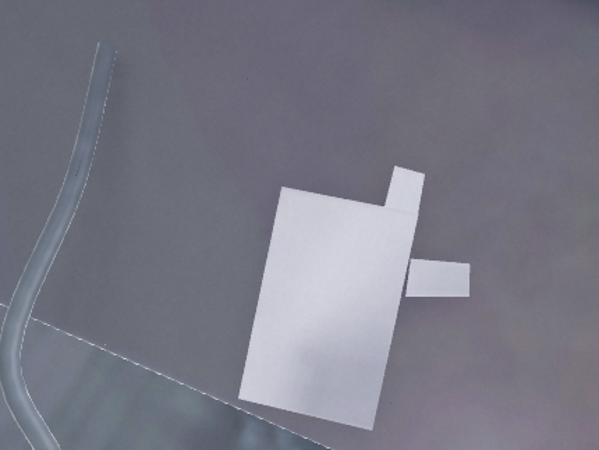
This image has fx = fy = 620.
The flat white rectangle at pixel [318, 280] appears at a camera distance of 6 inches.
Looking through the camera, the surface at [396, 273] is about 6 inches away.
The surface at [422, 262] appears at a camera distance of 6 inches.
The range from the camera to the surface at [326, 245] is 6 inches.
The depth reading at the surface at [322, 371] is 6 inches.
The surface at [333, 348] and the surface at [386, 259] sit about 1 inch from each other.
